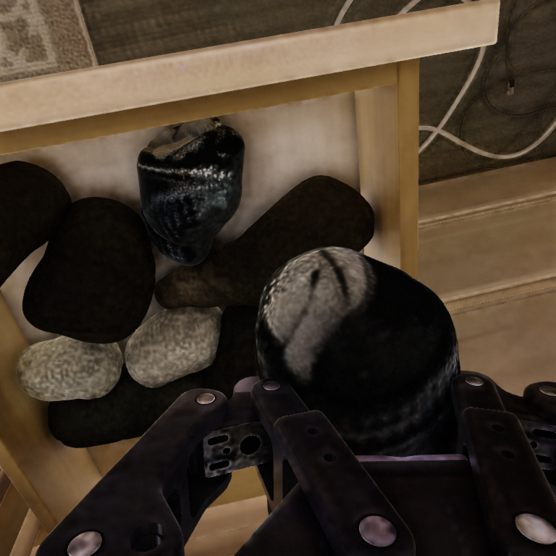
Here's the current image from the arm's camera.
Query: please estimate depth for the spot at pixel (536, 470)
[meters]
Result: 0.079
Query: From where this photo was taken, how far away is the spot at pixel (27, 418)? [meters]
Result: 0.344
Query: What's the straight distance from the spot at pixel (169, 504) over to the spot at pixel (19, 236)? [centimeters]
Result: 21.7
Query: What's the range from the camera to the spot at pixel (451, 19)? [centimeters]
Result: 19.5
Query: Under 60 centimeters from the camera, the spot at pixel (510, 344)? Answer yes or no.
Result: Yes
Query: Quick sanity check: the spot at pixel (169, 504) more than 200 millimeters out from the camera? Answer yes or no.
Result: No
